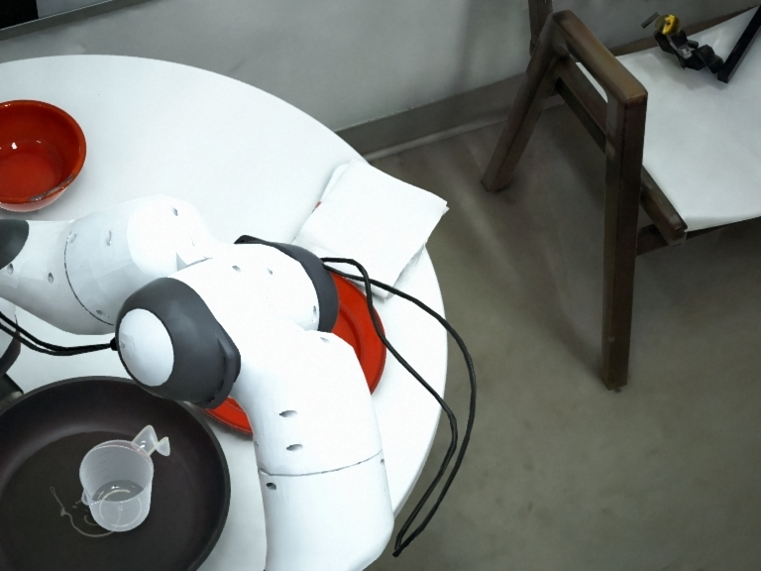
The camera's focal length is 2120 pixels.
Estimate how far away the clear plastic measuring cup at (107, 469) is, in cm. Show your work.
Physical span ≈ 8.7 cm
Opposite edges: (82, 460), (151, 485)
Apparent span = √((151 - 82)² + (485 - 460)²) = 73 px
Distance = focal length × physical span / apparent span = 2120 × 8.7 / 73 = 252.7 cm
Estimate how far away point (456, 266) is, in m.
3.600
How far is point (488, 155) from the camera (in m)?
3.743
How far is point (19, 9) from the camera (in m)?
3.086
